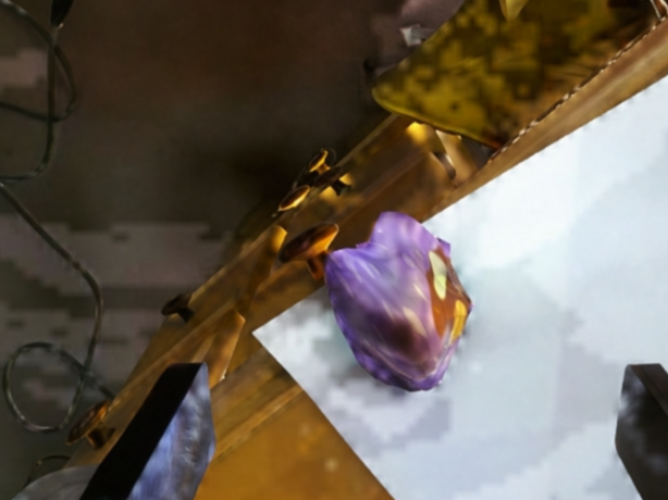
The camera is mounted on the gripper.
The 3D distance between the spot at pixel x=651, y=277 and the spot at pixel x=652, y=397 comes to 11.2 centimetres.
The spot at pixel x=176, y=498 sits 10.5 centimetres from the camera.
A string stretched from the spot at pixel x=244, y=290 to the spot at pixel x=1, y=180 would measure 79.2 centimetres.
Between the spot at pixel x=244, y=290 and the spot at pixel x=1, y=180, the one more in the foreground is the spot at pixel x=244, y=290.
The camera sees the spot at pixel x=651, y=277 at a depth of 19.6 centimetres.
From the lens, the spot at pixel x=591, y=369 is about 21.1 centimetres away.
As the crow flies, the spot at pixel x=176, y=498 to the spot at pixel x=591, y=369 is 16.4 centimetres.
